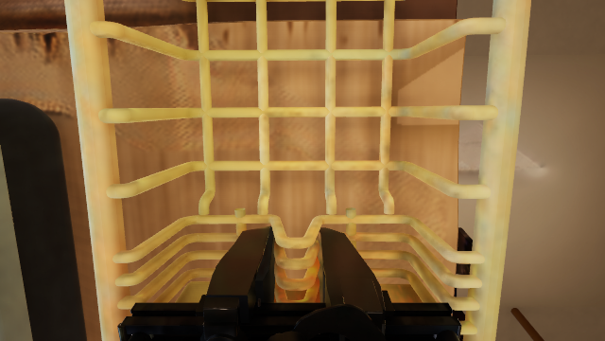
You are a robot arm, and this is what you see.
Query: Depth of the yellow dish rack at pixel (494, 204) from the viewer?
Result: It's roughly 4.2 inches from the lens.
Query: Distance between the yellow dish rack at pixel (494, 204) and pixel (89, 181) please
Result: That's roughly 4.9 inches.
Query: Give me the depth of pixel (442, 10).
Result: Somewhere near 6.8 inches.
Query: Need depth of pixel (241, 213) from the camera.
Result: It's about 5.9 inches away.
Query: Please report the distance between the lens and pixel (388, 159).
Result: Looks like 6.2 inches.
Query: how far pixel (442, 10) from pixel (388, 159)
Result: 3.2 inches
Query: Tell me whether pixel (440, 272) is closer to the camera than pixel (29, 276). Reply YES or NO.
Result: YES
